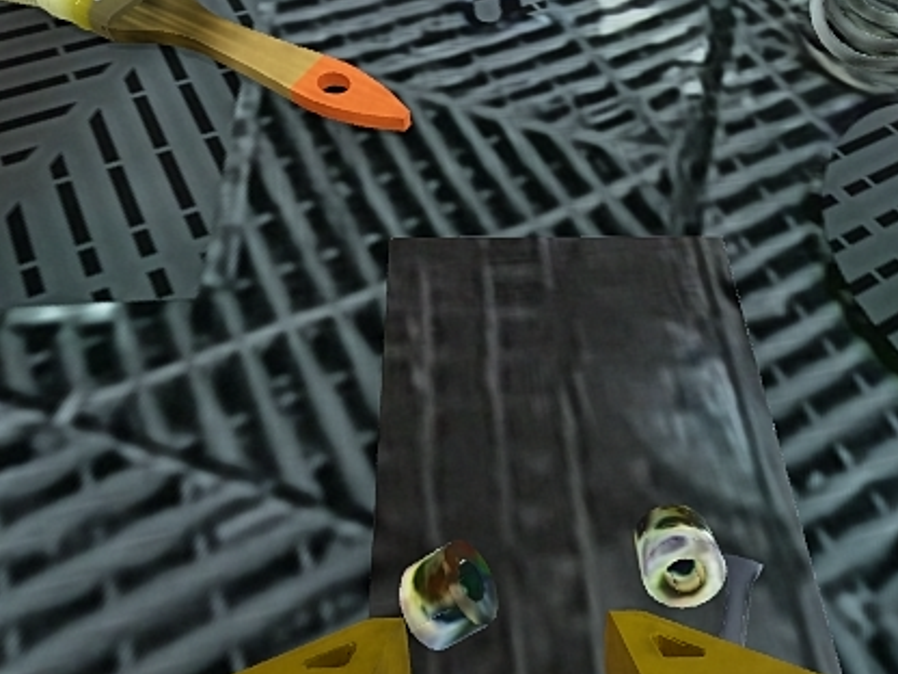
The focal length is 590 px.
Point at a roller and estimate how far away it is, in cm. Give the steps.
Position in the image: (659, 534)
Edges: (641, 574), (714, 538)
Apparent size = sqrt((714 - 641)^2 + (574 - 538)^2) = 81 px
True size: about 1.8 cm
Depth = focal length * true size / apparent size = 590 * 1.8 / 81 = 13.1 cm
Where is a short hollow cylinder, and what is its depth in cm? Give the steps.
Position in the image: (456, 608)
Edges: (425, 557), (469, 634)
Apparent size = sqrt((469 - 425)^2 + (634 - 557)^2) = 89 px
True size: about 1.7 cm
Depth = focal length * true size / apparent size = 590 * 1.7 / 89 = 11.3 cm
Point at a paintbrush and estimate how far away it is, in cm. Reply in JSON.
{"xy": [117, 1], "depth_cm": 21.1}
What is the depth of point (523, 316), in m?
0.171
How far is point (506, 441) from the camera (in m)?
0.154
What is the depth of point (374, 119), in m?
0.200
